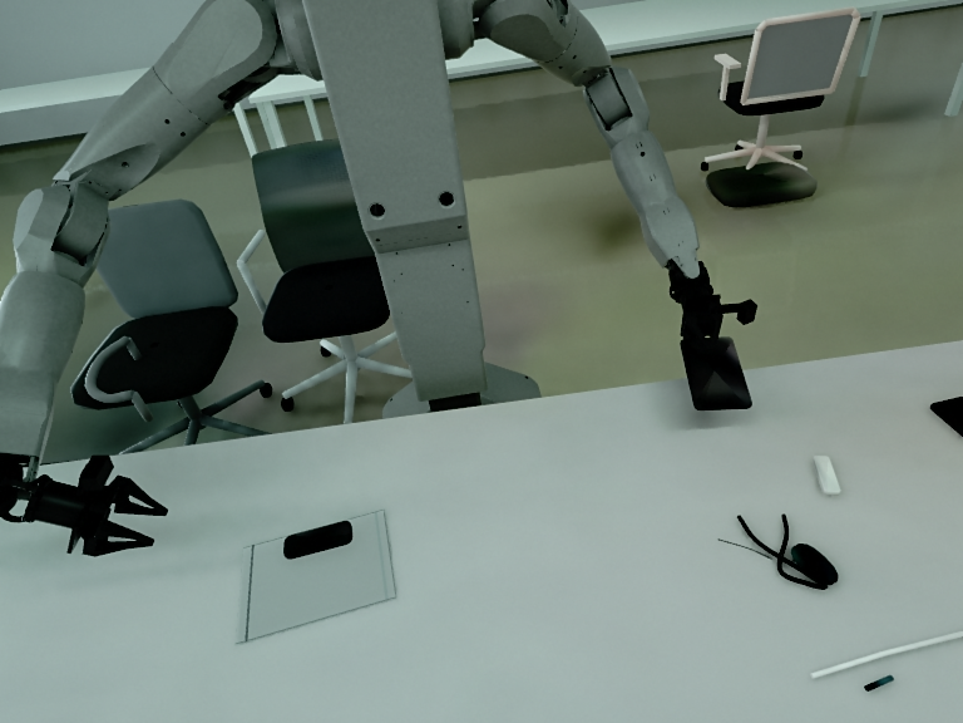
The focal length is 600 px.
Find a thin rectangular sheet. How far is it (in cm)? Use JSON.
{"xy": [280, 605], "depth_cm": 92.2}
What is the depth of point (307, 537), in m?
1.00
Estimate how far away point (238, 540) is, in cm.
103.1
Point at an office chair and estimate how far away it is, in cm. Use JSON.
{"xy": [324, 304], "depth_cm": 212.8}
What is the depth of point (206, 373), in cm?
193.0
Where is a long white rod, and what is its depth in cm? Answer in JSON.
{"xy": [932, 642], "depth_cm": 76.5}
